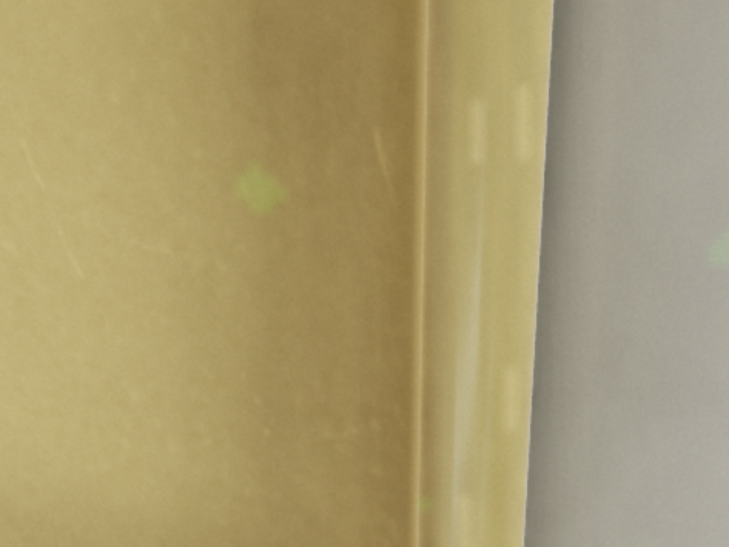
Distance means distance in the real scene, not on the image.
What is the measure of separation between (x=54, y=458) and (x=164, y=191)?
23 mm

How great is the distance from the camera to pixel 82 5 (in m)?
0.080

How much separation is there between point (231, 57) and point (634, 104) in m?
0.022

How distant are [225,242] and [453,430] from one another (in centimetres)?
2.2

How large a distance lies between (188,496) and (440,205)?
0.037 meters

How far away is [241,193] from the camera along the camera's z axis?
3.15 inches

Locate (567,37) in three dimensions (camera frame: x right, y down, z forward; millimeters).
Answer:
(11, -13, 76)

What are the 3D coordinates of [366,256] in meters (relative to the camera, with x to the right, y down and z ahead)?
(0.000, -0.001, 0.078)

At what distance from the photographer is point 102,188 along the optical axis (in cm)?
8.4

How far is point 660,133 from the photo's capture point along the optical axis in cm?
7.6

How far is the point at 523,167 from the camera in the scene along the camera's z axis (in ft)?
0.200

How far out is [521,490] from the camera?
69 mm

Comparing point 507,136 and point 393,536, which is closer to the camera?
point 507,136

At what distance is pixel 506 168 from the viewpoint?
0.198 feet

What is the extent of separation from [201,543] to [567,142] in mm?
36

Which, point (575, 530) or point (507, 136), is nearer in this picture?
point (507, 136)

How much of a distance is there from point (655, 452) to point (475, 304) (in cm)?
2.6

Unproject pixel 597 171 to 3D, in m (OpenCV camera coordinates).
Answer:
(0.013, -0.006, 0.078)

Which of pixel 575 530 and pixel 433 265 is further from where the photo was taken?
pixel 575 530

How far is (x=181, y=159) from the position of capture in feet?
0.266

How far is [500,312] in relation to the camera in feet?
0.208
